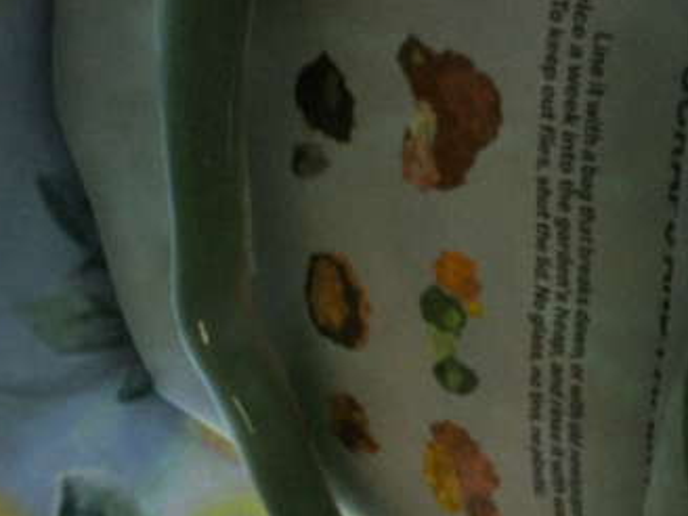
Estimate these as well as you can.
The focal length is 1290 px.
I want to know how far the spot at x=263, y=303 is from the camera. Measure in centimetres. around 26.3 centimetres
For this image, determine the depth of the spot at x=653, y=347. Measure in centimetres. around 19.1 centimetres
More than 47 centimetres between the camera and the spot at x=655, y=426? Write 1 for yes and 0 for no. 0
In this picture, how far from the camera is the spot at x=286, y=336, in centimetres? around 26.2 centimetres
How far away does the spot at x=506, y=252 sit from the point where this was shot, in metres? around 0.206 metres
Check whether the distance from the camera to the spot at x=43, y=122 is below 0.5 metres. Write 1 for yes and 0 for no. 1
